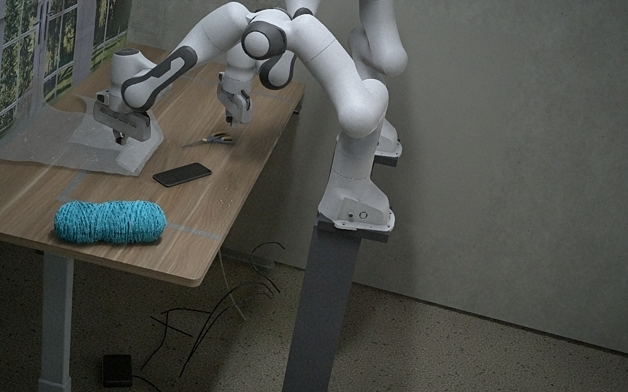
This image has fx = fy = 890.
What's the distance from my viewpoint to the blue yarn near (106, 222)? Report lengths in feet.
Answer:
Around 7.3 feet.
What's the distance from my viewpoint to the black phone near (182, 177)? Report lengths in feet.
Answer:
Around 8.6 feet.
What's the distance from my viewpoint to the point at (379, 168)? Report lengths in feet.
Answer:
Around 11.6 feet.
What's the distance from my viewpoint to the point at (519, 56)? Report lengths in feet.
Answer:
Around 10.5 feet.
